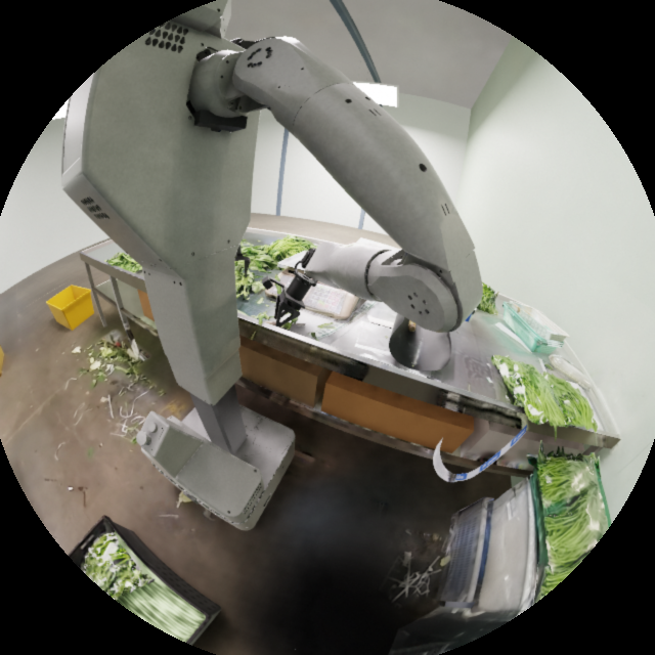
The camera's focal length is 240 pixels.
Estimate the camera's range to the plastic baskets seen at (525, 326). Answer: 85.0 cm
From where this photo was taken, how far away is point (343, 383)? Answer: 81.0 cm
Tell me the distance between point (373, 481) and the plastic baskets seen at (525, 326). Answer: 107.2 cm
In this picture, how far from the camera is point (341, 339)? Answer: 72.7 cm
